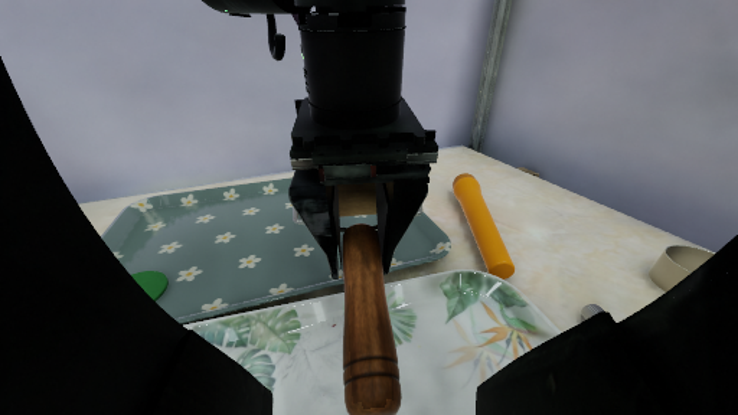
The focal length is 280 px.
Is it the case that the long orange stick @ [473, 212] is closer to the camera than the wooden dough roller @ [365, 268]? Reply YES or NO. NO
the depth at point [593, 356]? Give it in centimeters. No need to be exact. Around 4 cm
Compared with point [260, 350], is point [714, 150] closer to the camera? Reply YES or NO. NO
